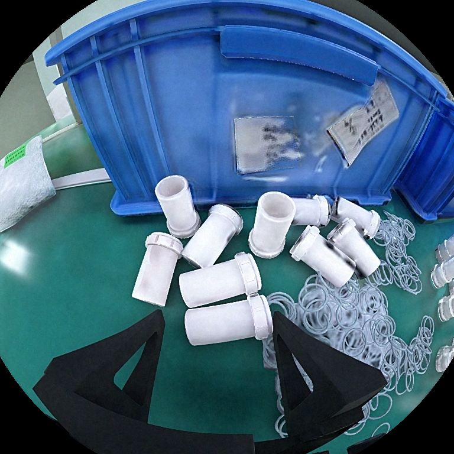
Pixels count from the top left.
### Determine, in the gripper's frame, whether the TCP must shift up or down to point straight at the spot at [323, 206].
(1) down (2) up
2

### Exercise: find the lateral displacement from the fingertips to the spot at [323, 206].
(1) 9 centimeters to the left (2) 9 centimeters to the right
2

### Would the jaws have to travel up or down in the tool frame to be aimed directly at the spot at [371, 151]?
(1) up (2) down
1

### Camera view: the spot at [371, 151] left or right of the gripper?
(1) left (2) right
2

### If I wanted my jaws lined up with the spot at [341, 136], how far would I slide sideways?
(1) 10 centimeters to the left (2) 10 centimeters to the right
2

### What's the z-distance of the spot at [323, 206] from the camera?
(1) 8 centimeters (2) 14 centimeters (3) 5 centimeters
2

